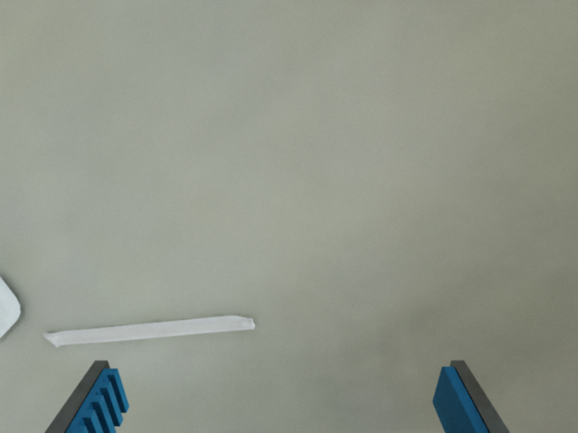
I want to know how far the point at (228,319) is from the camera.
20.1 centimetres
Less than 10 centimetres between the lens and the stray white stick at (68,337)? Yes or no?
no
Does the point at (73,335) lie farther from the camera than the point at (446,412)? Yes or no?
yes
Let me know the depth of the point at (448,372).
9.2 centimetres
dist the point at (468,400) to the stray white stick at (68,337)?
24.3 centimetres
